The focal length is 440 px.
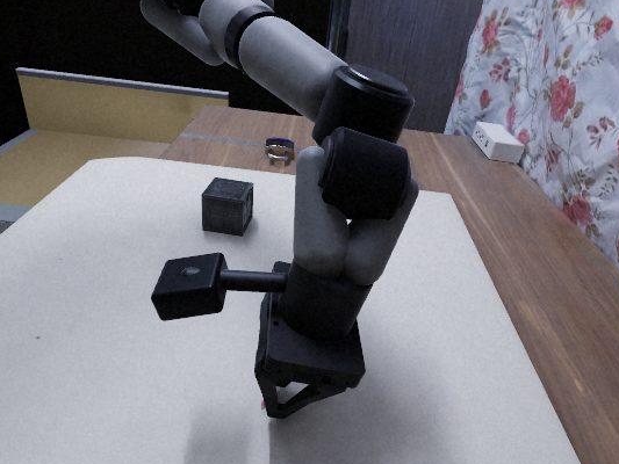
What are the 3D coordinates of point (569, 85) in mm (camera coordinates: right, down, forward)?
(444, -250, 713)

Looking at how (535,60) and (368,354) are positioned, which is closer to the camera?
(368,354)

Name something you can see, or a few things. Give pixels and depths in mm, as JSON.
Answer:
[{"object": "dark grey block", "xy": [232, 217], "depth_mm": 565}, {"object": "silver padlock", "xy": [273, 152], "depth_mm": 833}, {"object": "white power socket box", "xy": [489, 143], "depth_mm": 955}]

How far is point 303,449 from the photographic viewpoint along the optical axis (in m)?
0.339

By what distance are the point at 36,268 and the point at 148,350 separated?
0.182 meters

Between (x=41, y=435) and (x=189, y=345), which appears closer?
(x=41, y=435)

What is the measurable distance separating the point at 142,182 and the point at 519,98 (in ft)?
2.689

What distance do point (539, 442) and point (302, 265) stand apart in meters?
0.260

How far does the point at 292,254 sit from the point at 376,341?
0.545 feet

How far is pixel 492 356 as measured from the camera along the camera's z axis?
0.434 metres

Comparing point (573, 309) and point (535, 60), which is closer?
point (573, 309)

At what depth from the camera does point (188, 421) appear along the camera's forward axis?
351 millimetres

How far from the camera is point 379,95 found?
11.30 inches

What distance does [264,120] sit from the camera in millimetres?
1019

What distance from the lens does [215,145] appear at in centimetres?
85.9

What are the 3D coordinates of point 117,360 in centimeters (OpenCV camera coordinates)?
(-16.6, 11.2, 39.5)

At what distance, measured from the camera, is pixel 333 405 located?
0.374 m

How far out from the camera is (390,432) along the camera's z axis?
14.03 inches
